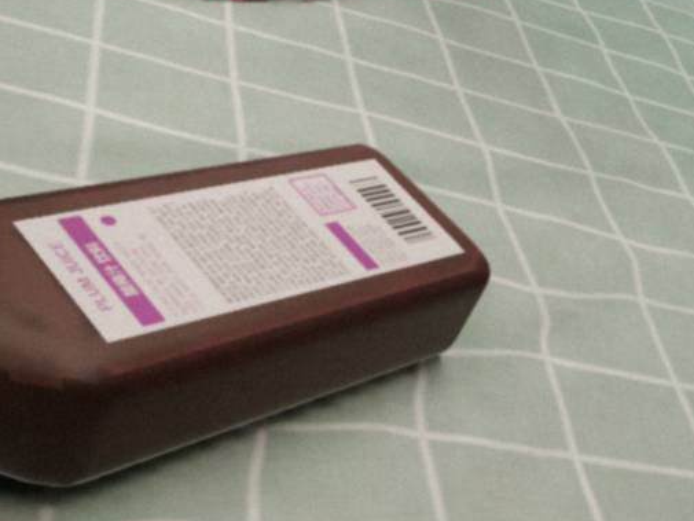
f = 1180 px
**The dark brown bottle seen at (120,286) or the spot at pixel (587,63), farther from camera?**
That would be the spot at pixel (587,63).

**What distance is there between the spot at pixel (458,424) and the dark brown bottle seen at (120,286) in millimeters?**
That's roughly 109 mm.

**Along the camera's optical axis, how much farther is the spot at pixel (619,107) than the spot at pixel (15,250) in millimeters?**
My estimate is 265 mm.

